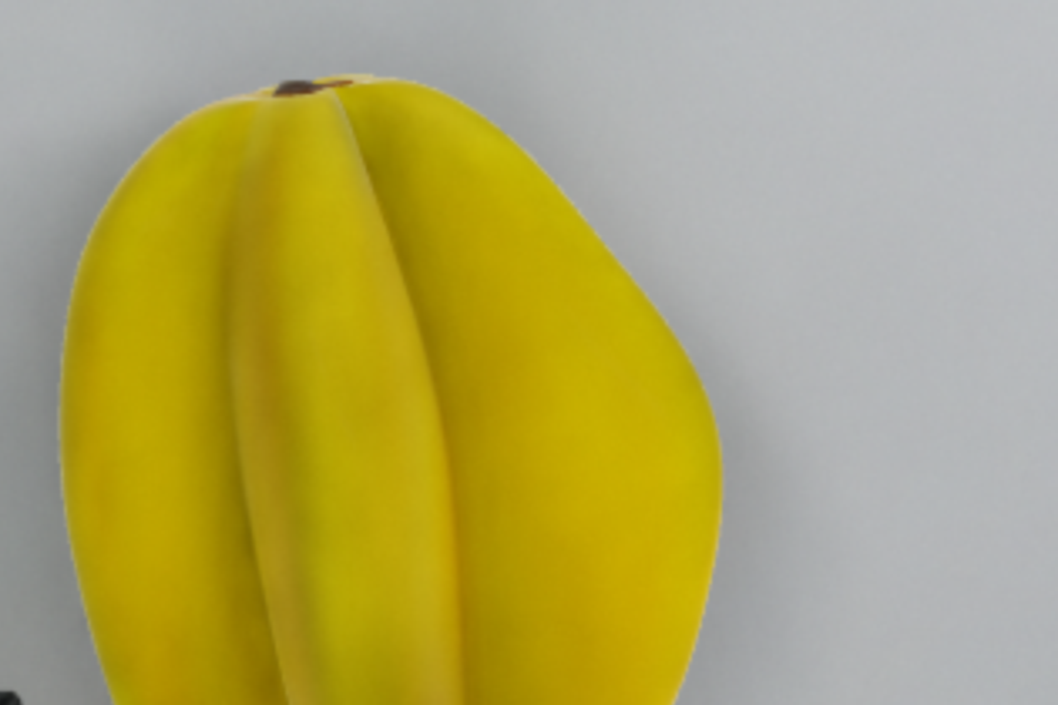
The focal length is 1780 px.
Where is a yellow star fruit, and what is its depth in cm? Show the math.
Location: (398, 619)
Endpoints: (64, 490), (722, 490)
Size in the image = 722 - 64 = 658 px
Physical size: about 7.6 cm
Distance = focal length * physical size / size in the image = 1780 * 7.6 / 658 = 20.6 cm
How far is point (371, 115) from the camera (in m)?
0.207
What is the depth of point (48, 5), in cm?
25.2
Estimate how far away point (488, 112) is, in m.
0.254
